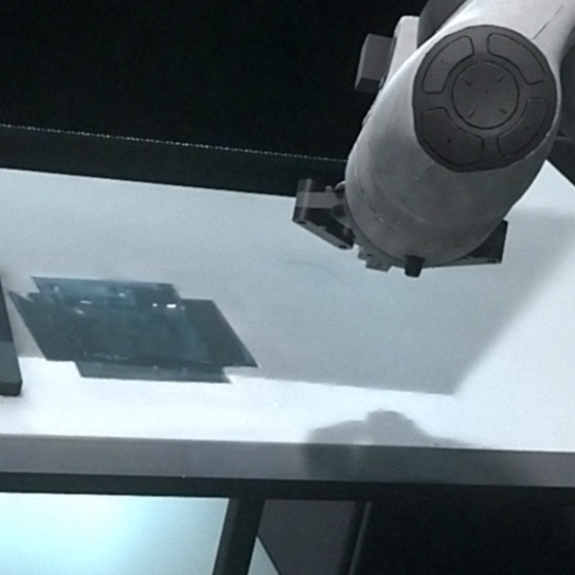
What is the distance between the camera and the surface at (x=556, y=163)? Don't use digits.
two hundred fifty-five centimetres
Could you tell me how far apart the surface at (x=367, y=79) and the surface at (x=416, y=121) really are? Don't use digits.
eighteen centimetres
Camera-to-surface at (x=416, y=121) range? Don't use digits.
one hundred nineteen centimetres
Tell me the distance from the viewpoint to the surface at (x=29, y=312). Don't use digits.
one hundred sixty-six centimetres
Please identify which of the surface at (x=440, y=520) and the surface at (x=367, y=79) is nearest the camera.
the surface at (x=367, y=79)
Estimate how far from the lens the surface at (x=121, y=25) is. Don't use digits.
one hundred forty-nine centimetres
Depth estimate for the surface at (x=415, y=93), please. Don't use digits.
one hundred nineteen centimetres
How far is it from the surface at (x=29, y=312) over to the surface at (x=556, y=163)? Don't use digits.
one hundred one centimetres
